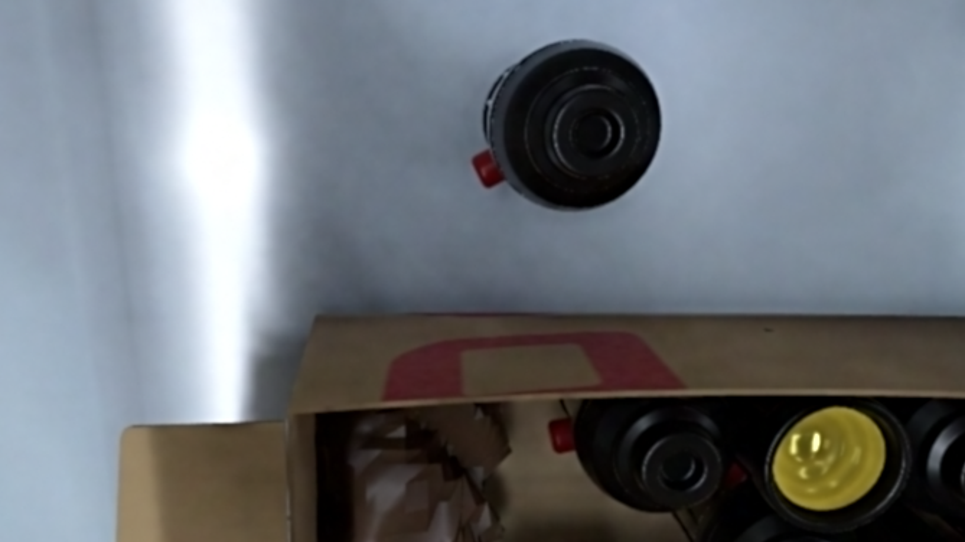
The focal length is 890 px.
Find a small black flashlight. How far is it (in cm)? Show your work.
Location: (567, 144)
Edge pixels: (549, 208), (592, 40)
Size in pixels = sqrt((592 - 549)^2 + (208 - 40)^2) = 173 px
True size: about 3.8 cm
Depth = focal length * true size / size in pixels = 890 * 3.8 / 173 = 19.5 cm
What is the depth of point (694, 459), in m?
0.208
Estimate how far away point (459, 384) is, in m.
0.194
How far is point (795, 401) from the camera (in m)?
0.206
